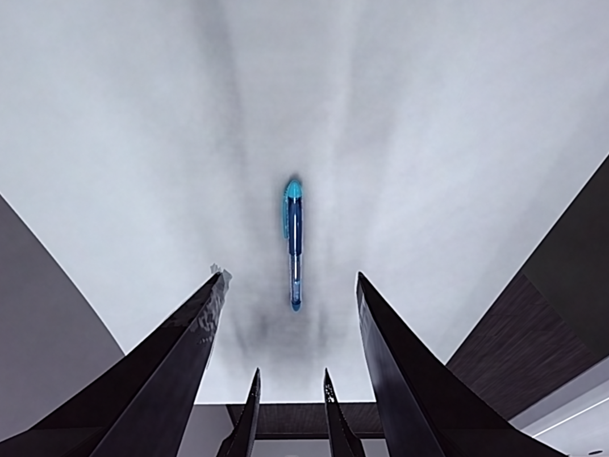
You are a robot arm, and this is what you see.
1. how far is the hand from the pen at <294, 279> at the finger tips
approx. 10.8 centimeters
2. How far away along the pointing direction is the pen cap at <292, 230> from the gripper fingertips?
approx. 7.0 centimeters
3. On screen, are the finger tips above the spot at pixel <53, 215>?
no
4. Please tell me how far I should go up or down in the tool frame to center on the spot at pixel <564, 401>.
down 20.1 centimeters
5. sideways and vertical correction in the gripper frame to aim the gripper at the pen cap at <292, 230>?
left 0.3 centimeters / down 2.0 centimeters
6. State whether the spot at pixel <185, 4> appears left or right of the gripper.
left
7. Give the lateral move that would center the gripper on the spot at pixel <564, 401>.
right 26.9 centimeters
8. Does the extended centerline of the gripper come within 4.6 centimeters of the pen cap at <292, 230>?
yes
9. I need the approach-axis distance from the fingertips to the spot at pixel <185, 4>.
approx. 7.3 centimeters
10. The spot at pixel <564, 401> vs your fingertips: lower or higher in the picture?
lower
